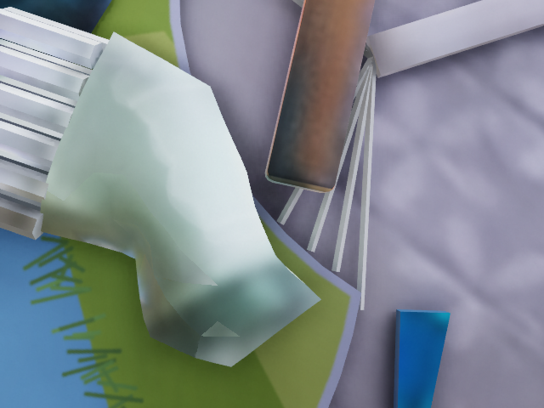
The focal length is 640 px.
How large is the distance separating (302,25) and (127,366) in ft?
0.32

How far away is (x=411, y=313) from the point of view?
0.554ft

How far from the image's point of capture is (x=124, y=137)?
14.7cm

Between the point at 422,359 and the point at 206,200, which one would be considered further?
the point at 422,359

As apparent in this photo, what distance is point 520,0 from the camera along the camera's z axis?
173mm

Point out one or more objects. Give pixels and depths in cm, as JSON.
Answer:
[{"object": "light green brush", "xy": [172, 206], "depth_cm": 14.0}, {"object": "small blue slab", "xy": [425, 357], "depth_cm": 16.9}]

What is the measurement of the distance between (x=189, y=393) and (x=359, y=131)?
0.08 metres

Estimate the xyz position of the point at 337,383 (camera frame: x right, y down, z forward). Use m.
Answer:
(0.017, 0.047, 0.168)

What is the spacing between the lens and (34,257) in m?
0.17

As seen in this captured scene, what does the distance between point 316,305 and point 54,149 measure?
0.08 m

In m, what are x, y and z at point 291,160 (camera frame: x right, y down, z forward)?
(0.005, -0.011, 0.156)

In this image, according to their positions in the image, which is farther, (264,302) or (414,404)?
(414,404)

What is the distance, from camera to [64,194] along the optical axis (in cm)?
14.9

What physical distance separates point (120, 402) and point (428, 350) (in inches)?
3.24

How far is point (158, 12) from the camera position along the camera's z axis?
17.0cm

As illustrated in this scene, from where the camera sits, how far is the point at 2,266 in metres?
0.17

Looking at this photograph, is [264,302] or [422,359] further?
[422,359]

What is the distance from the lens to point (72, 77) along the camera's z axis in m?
0.15
